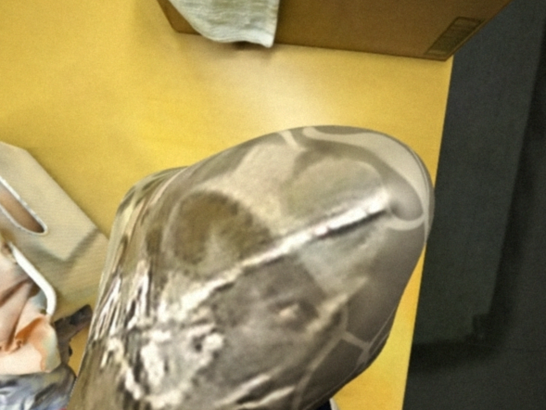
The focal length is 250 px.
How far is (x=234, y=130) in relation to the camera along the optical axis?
1.377ft

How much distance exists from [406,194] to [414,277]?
0.404 m

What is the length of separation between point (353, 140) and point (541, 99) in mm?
1801

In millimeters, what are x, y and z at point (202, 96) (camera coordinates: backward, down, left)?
(-425, -177, 115)

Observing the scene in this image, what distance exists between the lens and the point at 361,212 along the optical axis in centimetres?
6.9

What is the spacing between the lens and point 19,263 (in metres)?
0.245

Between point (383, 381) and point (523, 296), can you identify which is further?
point (523, 296)

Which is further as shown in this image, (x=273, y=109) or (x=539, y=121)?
(x=539, y=121)

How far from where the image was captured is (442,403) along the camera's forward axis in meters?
1.078

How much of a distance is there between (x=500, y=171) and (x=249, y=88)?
1374mm

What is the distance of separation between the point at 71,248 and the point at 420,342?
137.2 centimetres

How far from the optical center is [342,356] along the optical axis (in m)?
0.071

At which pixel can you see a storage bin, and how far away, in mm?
(64,273), 278 mm

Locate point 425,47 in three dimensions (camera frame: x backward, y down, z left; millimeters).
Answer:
(-399, -252, -247)

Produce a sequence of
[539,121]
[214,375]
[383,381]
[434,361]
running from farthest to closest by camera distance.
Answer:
[539,121]
[434,361]
[383,381]
[214,375]

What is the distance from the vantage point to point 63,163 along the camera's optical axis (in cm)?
41.8

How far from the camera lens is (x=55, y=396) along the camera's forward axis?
0.847ft

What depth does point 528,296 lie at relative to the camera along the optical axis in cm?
111.3
